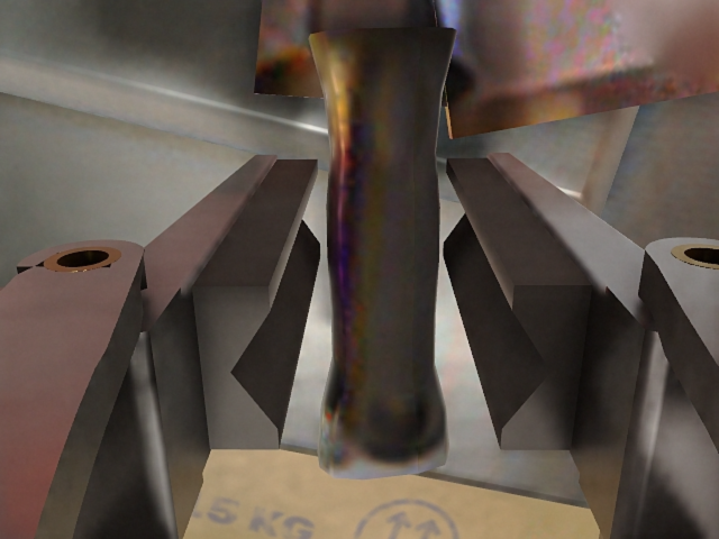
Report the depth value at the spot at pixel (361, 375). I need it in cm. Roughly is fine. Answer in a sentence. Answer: Along the camera's viewing axis, the spot at pixel (361, 375) is 12 centimetres out.
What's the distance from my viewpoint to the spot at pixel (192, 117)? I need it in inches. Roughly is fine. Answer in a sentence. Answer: The range from the camera to the spot at pixel (192, 117) is 6 inches.
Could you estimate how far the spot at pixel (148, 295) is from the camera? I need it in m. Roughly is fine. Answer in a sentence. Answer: The spot at pixel (148, 295) is at a depth of 0.06 metres.
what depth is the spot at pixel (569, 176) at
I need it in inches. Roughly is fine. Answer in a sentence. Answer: The spot at pixel (569, 176) appears at a camera distance of 6 inches.
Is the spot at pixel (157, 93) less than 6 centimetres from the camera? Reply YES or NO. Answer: NO
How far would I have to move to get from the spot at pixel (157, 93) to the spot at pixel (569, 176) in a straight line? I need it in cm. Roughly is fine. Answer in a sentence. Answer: The distance separating the spot at pixel (157, 93) and the spot at pixel (569, 176) is roughly 9 centimetres.
